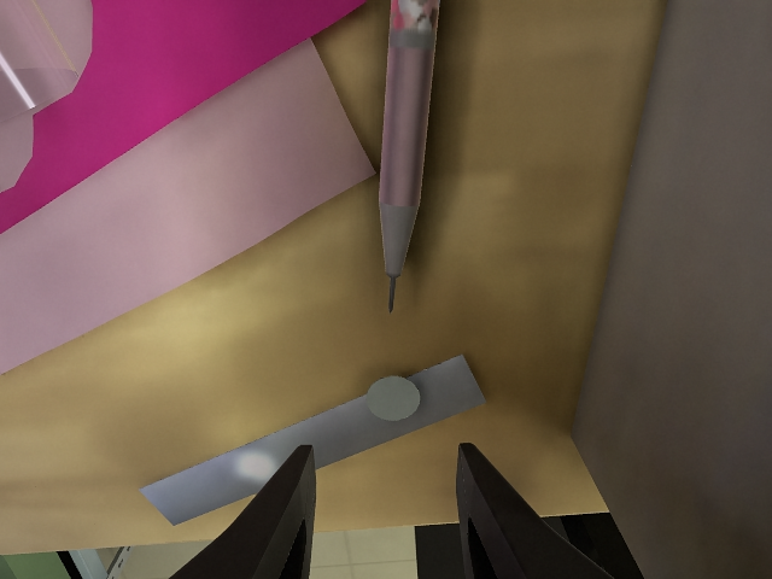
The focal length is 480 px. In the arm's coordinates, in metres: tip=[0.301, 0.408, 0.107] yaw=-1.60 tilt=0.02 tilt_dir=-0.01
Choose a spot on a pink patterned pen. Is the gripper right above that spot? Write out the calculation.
Pink patterned pen: pixel (410, 56)
Where the gripper would land: (384, 370)
Offset right in the image ≈ 0.006 m
Offset up in the image ≈ 0.084 m
Image right, in the arm's axes = (cos(yaw), sin(yaw)) = (cos(-1.60), sin(-1.60)) = (-0.029, -1.000)
Image up, in the arm's axes = (-sin(yaw), cos(yaw)) = (1.000, -0.029)
Move = offset right · image right + offset up · image up = 0.006 · (-0.029, -1.000) + 0.084 · (1.000, -0.029) = (0.084, -0.008) m
Target = tip + move = (0.301, 0.408) + (0.084, -0.008) = (0.385, 0.400) m
Distance to move = √(0.084² + (-0.008)²) = 0.084 m
Lined up (within 0.02 m)? 0.084 ≥ 0.02, so no
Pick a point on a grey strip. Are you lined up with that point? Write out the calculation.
Grey strip: pixel (343, 431)
Where the gripper would land: (384, 370)
Offset right in the image ≈ -0.013 m
Offset up in the image ≈ -0.020 m
Image right, in the arm's axes = (cos(yaw), sin(yaw)) = (cos(-1.60), sin(-1.60)) = (-0.029, -1.000)
Image up, in the arm's axes = (-sin(yaw), cos(yaw)) = (1.000, -0.029)
Move = offset right · image right + offset up · image up = -0.013 · (-0.029, -1.000) + (-0.020) · (1.000, -0.029) = (-0.020, 0.014) m
Target = tip + move = (0.301, 0.408) + (-0.020, 0.014) = (0.281, 0.422) m
Distance to move = √((-0.020)² + 0.014²) = 0.024 m
Lined up (within 0.02 m)? 0.024 ≥ 0.02, so no
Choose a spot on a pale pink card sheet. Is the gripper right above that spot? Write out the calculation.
Pale pink card sheet: pixel (79, 282)
Where the gripper would land: (384, 370)
Offset right in the image ≈ -0.081 m
Offset up in the image ≈ 0.031 m
Image right, in the arm's axes = (cos(yaw), sin(yaw)) = (cos(-1.60), sin(-1.60)) = (-0.029, -1.000)
Image up, in the arm's axes = (-sin(yaw), cos(yaw)) = (1.000, -0.029)
Move = offset right · image right + offset up · image up = -0.081 · (-0.029, -1.000) + 0.031 · (1.000, -0.029) = (0.033, 0.080) m
Target = tip + move = (0.301, 0.408) + (0.033, 0.080) = (0.334, 0.488) m
Distance to move = √(0.033² + 0.080²) = 0.087 m
Lined up (within 0.02 m)? 0.087 ≥ 0.02, so no
